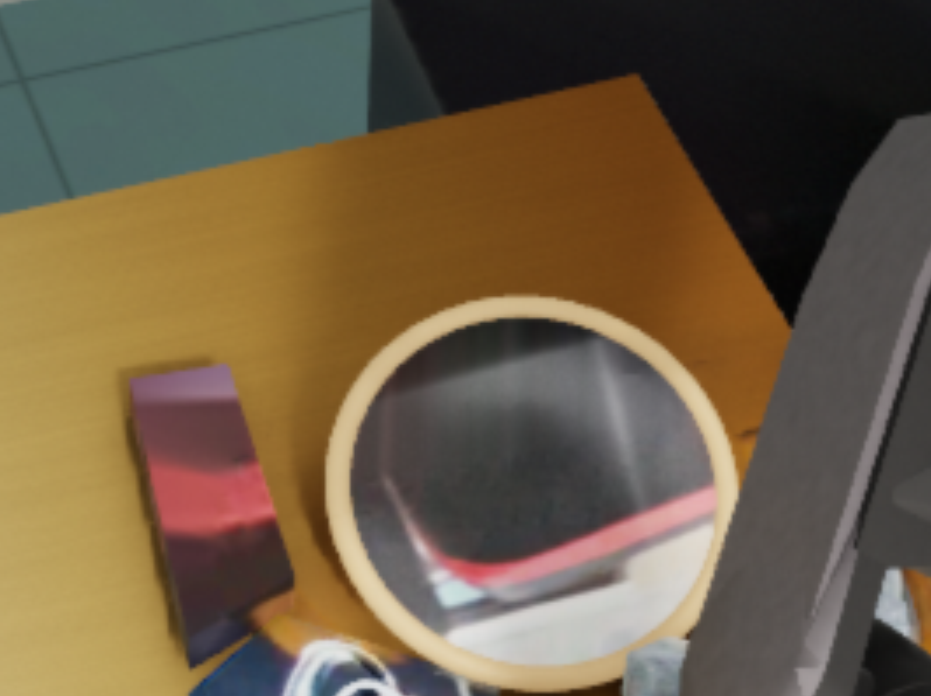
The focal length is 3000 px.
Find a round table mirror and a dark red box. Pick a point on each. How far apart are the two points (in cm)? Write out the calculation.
Round table mirror: pixel (449, 508), depth ≈ 116.3 cm
Dark red box: pixel (201, 533), depth ≈ 117.0 cm
Difference across the image ≈ 9.7 cm
Depth difference = 117.0 − 116.3 = 0.7 cm
Straight-line distance = √(difference across the image² + depth difference²) = √(9.7² + 0.7²) = 9.7 cm
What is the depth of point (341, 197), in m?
1.336
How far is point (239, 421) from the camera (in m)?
1.212
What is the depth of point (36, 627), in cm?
116.2
